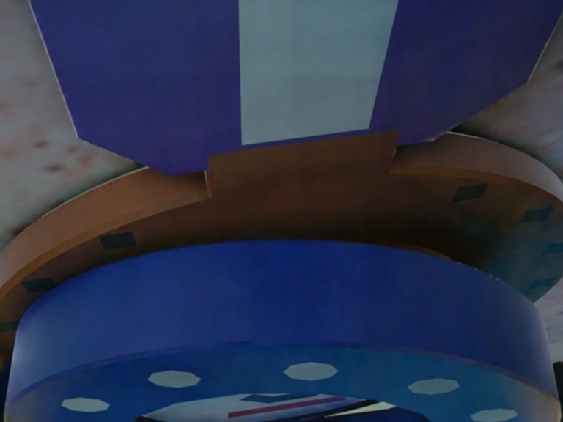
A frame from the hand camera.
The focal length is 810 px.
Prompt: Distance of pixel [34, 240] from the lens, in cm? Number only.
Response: 7.6

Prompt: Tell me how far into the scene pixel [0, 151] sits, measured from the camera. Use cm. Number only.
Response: 6.7

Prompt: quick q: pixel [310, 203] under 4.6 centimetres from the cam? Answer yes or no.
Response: No.

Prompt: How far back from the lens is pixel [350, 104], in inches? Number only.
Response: 2.4

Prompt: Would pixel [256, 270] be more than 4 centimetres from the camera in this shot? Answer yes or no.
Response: Yes.

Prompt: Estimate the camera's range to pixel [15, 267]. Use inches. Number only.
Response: 3.1

